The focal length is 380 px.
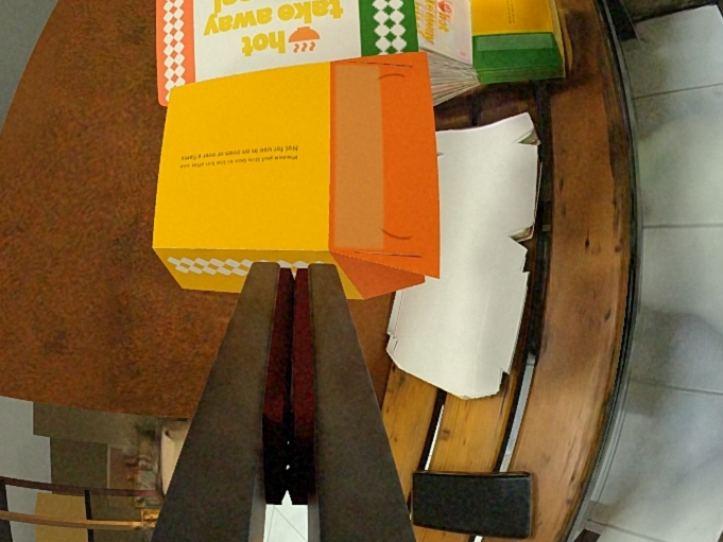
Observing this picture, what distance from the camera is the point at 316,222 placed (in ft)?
0.508

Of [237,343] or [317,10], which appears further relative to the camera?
[317,10]

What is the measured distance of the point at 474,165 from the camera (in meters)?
0.452

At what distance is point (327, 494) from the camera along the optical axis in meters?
0.026

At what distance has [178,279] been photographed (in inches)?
7.75

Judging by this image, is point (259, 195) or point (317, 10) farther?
point (317, 10)

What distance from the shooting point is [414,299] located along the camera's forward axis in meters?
0.499

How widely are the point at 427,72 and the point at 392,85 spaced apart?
0.020m

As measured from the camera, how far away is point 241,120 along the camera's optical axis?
0.533 ft

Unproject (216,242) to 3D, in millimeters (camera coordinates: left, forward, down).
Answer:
(64, 160, -13)

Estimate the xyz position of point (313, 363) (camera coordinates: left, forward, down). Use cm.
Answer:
(0.5, 4.3, 1.1)

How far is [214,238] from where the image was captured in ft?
0.527

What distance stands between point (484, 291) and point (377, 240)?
0.297 meters

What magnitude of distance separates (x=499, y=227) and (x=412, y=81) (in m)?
0.288

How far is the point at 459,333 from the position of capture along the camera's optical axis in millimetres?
435

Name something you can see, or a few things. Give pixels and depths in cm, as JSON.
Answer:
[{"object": "flattened white carton", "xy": [492, 185], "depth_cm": 42.9}, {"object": "black phone", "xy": [454, 504], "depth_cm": 38.5}, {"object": "box", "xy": [315, 84], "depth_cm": 15.8}]

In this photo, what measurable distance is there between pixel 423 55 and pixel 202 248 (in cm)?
14.1

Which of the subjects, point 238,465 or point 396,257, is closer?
point 238,465
